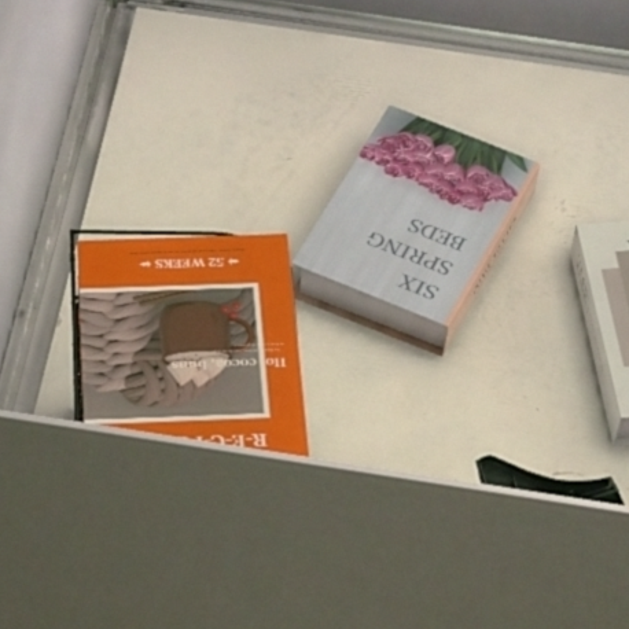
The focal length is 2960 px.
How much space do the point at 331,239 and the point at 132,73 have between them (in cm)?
30.9

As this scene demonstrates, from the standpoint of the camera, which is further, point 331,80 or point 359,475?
point 331,80

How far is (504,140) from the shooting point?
9.384 feet

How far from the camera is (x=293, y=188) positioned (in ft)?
9.216

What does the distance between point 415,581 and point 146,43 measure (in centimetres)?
144.2

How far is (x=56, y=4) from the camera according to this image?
8.947 ft

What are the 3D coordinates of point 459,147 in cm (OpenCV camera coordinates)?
(13.7, -15.7, 279.3)

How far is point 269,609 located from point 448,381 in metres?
1.103

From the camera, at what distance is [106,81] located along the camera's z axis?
9.558 feet

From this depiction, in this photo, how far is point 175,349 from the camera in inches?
93.31

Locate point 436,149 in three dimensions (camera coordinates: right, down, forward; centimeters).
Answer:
(11.5, -15.6, 279.0)

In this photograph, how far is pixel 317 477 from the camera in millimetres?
1487

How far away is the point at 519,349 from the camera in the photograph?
8.875 feet

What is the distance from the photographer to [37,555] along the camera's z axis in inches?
62.32

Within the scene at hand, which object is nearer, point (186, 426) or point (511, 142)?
point (186, 426)

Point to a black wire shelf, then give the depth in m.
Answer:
(76, 341), 2.371 m

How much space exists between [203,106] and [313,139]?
11.3 centimetres

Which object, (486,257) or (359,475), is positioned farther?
(486,257)
